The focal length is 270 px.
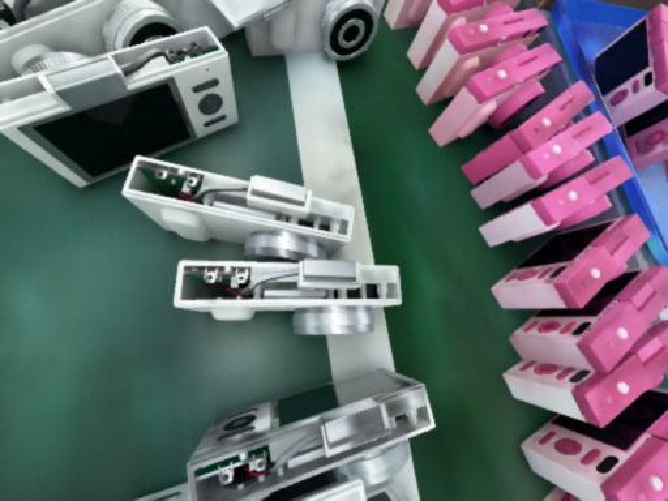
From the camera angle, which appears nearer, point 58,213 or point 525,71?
point 58,213

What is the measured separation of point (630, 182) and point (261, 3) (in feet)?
1.32

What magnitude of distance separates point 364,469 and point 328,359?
0.230 feet

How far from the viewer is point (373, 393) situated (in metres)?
0.14

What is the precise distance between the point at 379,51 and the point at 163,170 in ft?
0.89

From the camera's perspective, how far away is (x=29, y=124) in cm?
12.6

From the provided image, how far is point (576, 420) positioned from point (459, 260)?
0.16 metres

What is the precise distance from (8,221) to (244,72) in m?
0.19

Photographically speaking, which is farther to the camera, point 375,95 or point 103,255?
point 375,95

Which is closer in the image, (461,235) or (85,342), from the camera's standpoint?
(85,342)

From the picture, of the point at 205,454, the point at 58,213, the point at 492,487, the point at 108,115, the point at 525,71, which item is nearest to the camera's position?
the point at 205,454

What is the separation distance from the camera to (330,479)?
5.10 inches

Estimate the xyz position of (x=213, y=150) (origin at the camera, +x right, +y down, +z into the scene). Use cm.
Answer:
(-9.3, -7.7, 20.6)

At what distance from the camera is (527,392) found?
21.3 cm

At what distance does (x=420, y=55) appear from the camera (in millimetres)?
284

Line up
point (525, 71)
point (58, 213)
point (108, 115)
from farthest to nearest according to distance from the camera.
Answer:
point (525, 71)
point (58, 213)
point (108, 115)

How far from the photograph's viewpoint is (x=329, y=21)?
21.5 cm

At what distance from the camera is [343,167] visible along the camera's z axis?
23.1cm

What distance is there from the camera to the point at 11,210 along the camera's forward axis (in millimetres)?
165

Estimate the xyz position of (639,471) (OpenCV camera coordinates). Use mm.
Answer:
(190, 137, 165)

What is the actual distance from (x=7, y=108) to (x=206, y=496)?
19.8 centimetres

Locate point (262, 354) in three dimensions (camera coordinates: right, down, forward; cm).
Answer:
(-4.8, 7.1, 18.1)

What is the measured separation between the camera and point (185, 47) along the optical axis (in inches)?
6.27
